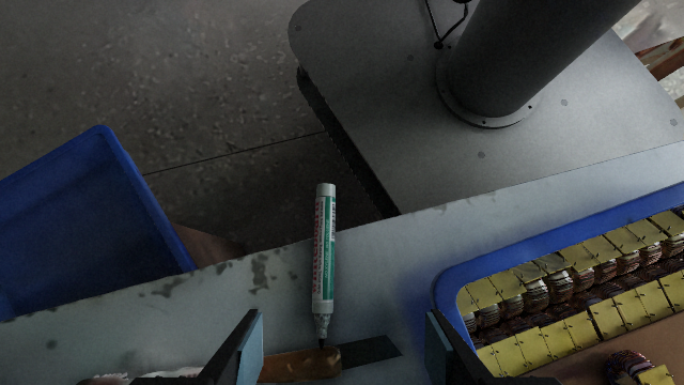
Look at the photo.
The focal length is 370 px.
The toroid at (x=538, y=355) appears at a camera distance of 254 millimetres.
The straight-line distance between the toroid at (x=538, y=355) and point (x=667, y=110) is 665 millimetres.
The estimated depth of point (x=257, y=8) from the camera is 1181 millimetres.
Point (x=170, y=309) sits 292 millimetres from the camera.
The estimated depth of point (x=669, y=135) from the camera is 657 millimetres.
